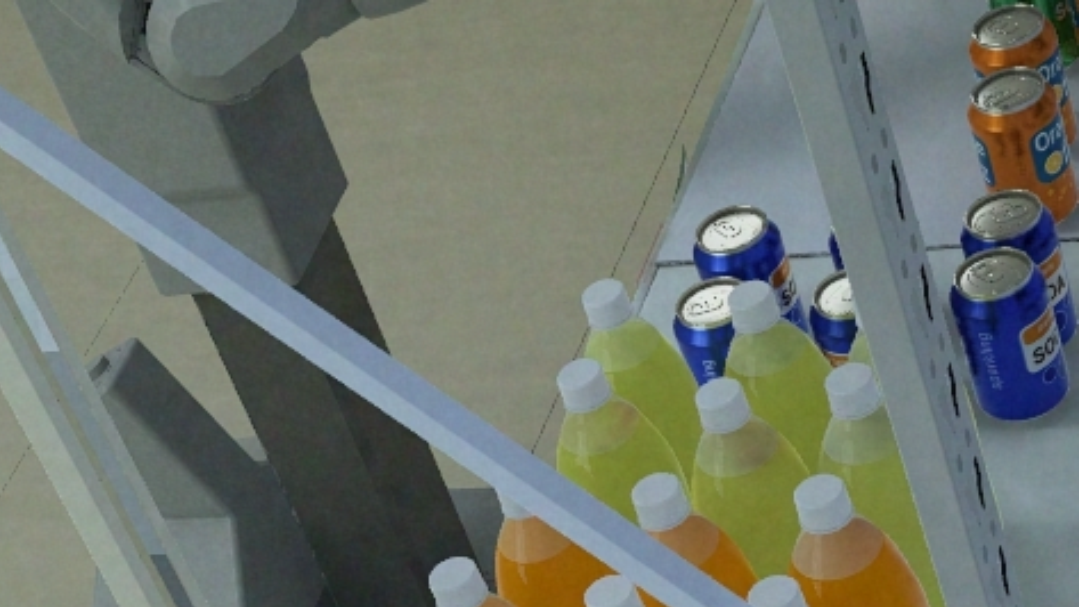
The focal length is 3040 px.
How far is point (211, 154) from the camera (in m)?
2.802
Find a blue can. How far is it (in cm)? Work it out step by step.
Location: (1009, 357)
Edge pixels: (987, 249), (1029, 419)
Span in pixels = sqrt((1029 - 987)^2 + (419 - 249)^2) = 175 px
True span: about 12.3 cm
Depth = focal length * true span / span in pixels = 3040 * 12.3 / 175 = 213.7 cm
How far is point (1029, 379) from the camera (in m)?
2.102
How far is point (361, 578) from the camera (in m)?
3.196
